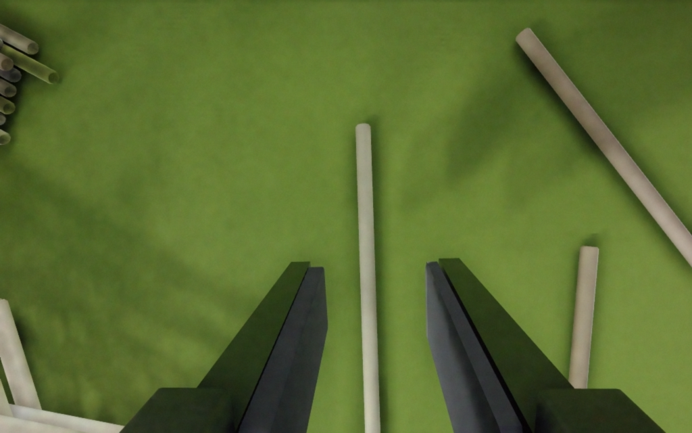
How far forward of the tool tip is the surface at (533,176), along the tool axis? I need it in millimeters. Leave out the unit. 34
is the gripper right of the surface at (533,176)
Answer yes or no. no
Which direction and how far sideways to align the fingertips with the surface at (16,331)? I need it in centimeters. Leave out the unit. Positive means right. -10.2
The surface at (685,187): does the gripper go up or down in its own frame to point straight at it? up
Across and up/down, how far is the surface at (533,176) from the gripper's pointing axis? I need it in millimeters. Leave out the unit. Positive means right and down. (44, -21)
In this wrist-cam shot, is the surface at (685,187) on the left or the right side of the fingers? right
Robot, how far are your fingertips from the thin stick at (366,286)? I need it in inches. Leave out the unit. 1.0
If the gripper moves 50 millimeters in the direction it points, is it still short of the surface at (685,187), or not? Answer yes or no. no
